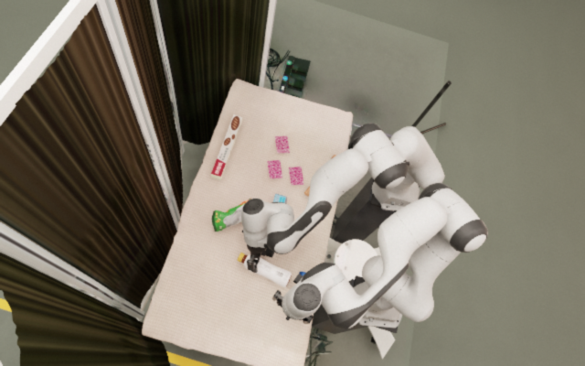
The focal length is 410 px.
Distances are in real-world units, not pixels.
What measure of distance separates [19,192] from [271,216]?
73.8cm

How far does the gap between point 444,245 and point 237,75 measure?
1.286 m

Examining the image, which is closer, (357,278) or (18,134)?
(18,134)

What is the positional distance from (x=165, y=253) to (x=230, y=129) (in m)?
0.751

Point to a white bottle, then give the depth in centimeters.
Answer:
(276,273), 158.4 centimeters

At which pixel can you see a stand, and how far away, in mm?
(449,83), 2086 mm

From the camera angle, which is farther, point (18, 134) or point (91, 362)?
point (91, 362)

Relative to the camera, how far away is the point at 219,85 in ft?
6.621

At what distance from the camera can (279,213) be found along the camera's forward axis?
4.498 ft

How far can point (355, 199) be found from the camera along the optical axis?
7.061 ft

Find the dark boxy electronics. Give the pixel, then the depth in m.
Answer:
(291, 72), 2.920 m

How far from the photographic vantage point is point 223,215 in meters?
1.641

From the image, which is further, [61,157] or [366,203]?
[366,203]

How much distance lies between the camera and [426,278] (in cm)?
125.0

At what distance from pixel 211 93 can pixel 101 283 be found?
104.1 cm

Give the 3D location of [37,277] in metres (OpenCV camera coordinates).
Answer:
(-0.501, 0.186, 0.814)

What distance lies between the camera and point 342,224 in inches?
90.34

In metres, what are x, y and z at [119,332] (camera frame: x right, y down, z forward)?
(-0.492, 0.424, 1.173)

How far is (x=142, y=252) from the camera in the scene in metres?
1.709

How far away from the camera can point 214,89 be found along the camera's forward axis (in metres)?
2.028
